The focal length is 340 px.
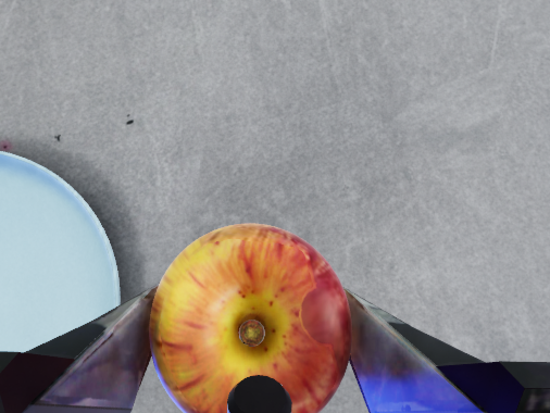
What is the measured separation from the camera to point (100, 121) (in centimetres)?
24.6

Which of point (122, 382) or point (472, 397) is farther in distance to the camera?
point (122, 382)

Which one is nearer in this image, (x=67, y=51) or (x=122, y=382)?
(x=122, y=382)

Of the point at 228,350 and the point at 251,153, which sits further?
the point at 251,153

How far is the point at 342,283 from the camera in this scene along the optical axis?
0.240 m

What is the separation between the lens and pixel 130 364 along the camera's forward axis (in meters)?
0.098

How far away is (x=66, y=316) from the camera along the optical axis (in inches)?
8.41

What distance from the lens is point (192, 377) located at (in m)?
0.096

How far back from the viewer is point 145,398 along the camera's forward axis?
0.213 meters

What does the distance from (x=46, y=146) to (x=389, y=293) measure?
26.5 centimetres

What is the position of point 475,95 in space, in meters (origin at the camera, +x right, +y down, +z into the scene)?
(0.149, -0.083, 0.277)

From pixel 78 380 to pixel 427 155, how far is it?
258 millimetres

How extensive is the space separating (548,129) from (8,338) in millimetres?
408

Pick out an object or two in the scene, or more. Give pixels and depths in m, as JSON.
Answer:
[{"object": "apple", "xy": [298, 302], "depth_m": 0.106}]

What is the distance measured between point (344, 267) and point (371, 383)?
13.9 cm

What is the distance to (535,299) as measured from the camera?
0.823ft

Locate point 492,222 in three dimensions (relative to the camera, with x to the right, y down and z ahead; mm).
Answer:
(154, 12, 259)

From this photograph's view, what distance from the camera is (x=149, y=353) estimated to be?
11.3 centimetres
